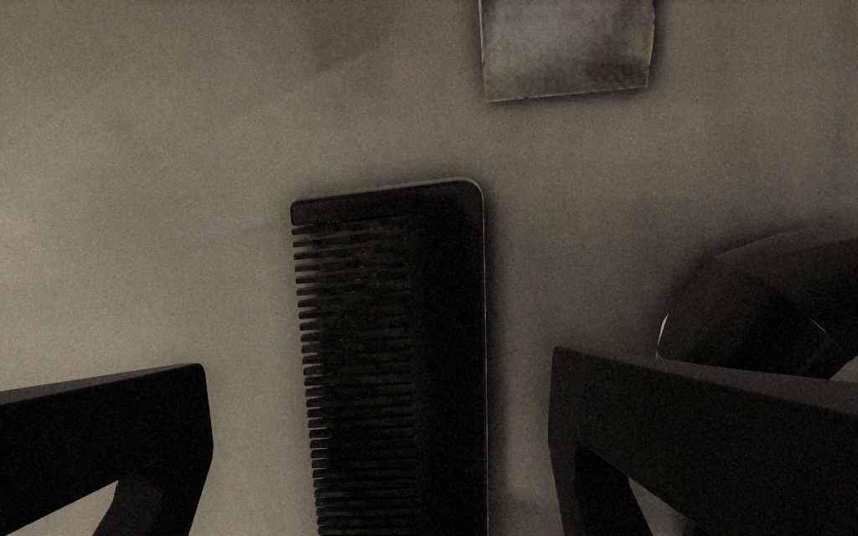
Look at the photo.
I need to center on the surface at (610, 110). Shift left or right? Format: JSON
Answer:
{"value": "right"}
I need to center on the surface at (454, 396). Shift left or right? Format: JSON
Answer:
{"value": "right"}
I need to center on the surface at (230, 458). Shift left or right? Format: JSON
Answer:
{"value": "left"}
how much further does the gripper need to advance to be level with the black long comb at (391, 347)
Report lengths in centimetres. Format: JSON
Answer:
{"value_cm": 1.6}
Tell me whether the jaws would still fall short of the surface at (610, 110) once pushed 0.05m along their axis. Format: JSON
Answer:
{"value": false}
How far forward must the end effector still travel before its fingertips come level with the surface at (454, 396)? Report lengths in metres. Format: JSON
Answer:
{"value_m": 0.016}
